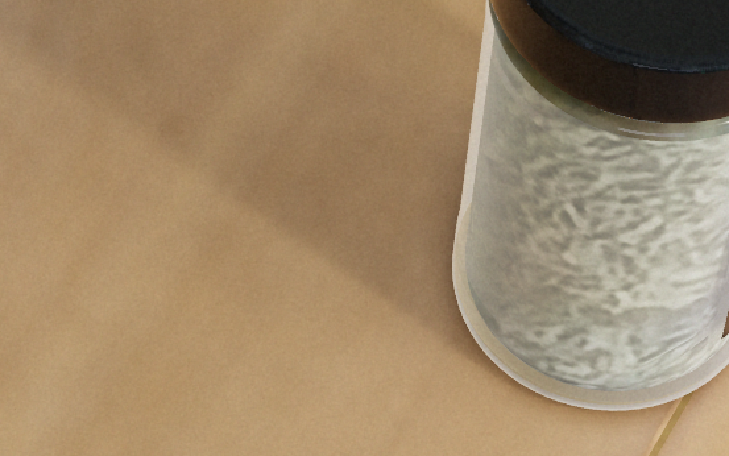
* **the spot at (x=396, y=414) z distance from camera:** 59.5 cm.
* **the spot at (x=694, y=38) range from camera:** 52.1 cm.
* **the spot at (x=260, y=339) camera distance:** 60.0 cm.
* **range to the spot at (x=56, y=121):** 61.7 cm.
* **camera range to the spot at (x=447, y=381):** 59.8 cm.
